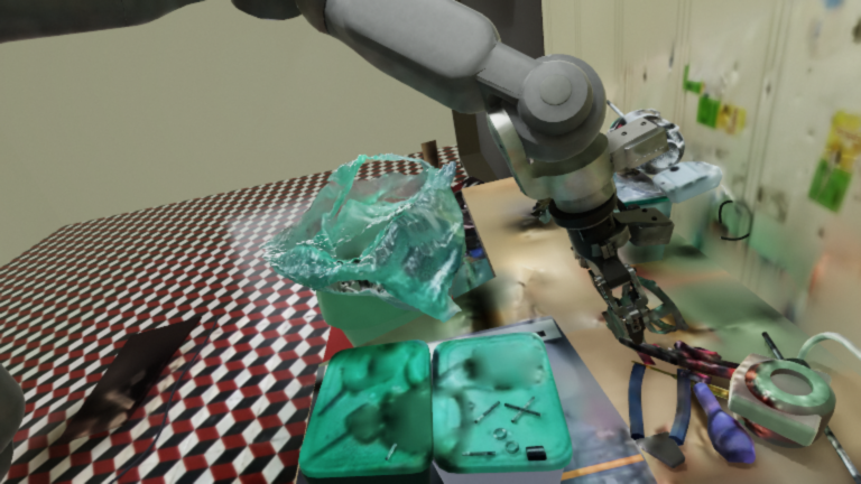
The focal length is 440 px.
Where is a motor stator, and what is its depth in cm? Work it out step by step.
Pixel: (757, 394)
Edge pixels: (767, 441), (793, 361)
Size in the image = √((793 - 767)² + (441 - 361)²) = 84 px
Real size ≈ 8.3 cm
Depth = focal length × real size / size in the image = 440 × 8.3 / 84 = 43.5 cm
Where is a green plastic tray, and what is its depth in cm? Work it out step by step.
Pixel: (463, 428)
Edge pixels: (433, 409), (561, 407)
Size in the image = √((561 - 433)² + (409 - 407)²) = 128 px
Real size ≈ 13.4 cm
Depth = focal length × real size / size in the image = 440 × 13.4 / 128 = 46.1 cm
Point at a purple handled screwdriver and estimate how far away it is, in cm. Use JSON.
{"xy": [731, 438], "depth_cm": 43.3}
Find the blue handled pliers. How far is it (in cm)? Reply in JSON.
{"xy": [655, 444], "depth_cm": 45.9}
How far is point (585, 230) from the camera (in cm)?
46.0
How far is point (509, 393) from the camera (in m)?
0.479
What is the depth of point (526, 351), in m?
0.528
